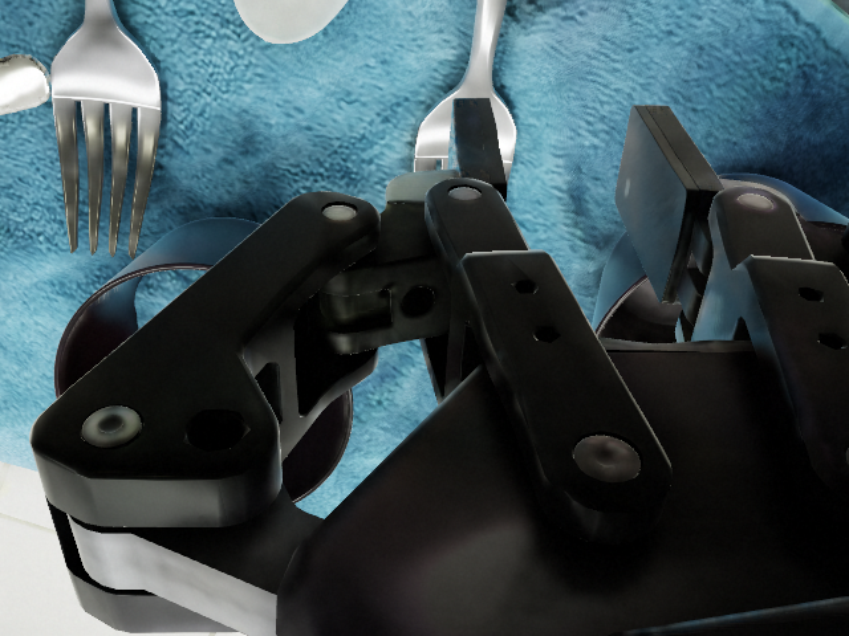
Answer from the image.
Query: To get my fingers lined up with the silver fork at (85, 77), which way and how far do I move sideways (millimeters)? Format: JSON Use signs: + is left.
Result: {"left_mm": 119}
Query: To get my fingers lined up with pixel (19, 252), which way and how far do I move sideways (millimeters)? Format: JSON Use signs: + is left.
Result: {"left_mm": 153}
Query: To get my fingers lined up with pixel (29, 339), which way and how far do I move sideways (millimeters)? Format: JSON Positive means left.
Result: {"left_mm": 160}
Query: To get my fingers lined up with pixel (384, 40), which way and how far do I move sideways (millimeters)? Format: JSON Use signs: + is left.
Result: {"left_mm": 35}
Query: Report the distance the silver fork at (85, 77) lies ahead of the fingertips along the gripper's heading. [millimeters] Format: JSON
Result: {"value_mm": 79}
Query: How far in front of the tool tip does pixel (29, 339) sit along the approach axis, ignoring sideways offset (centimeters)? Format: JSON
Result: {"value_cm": 8.0}
